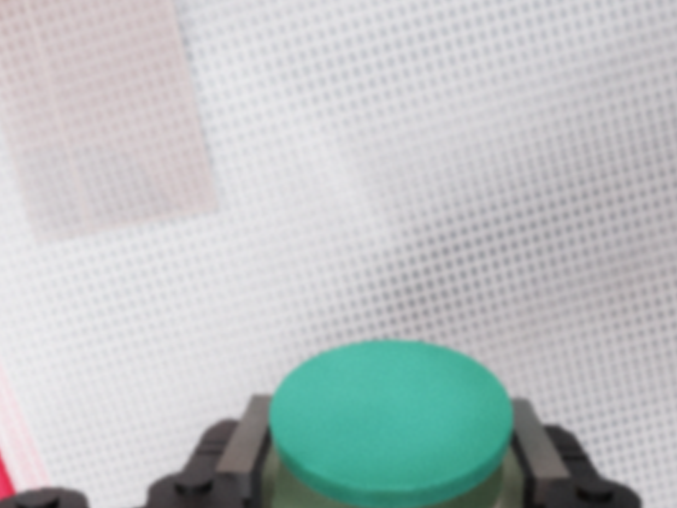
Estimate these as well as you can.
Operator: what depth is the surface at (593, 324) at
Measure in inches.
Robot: The surface at (593, 324) sits about 8.4 inches away.
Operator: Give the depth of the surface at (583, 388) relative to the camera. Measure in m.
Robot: Close to 0.217 meters.
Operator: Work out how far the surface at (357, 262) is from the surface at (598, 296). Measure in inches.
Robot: The distance is about 2.4 inches.
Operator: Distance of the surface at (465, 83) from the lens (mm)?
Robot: Around 208 millimeters.
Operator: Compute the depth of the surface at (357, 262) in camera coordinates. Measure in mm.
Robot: That's 210 millimeters.
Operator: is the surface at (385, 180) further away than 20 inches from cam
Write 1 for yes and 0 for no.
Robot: 0
